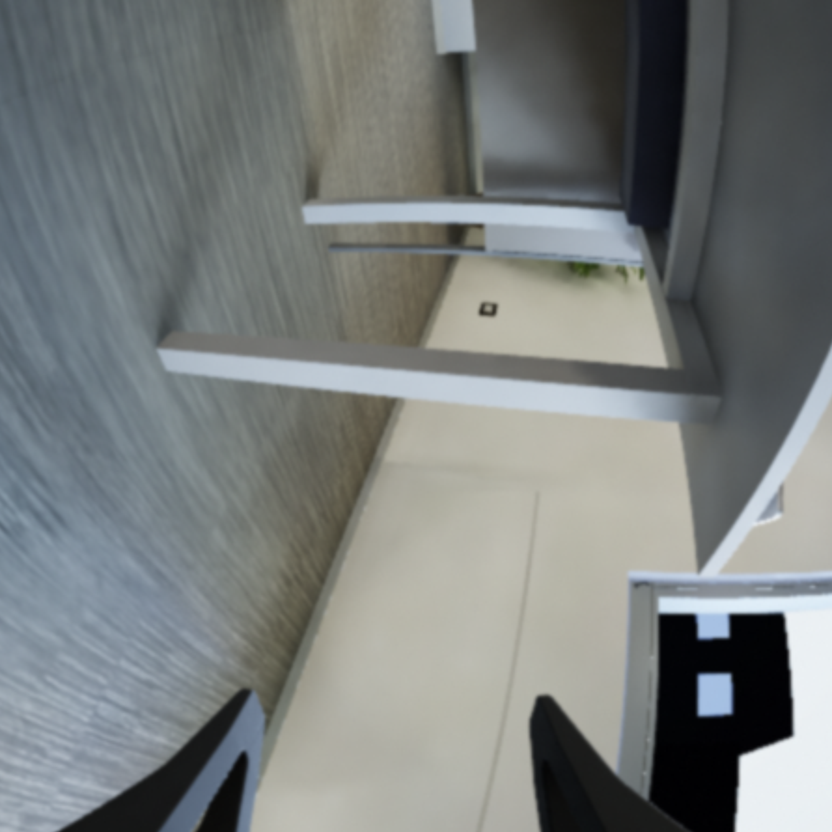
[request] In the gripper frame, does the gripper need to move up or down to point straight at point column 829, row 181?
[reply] Up
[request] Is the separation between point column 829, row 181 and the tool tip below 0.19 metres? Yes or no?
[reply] No
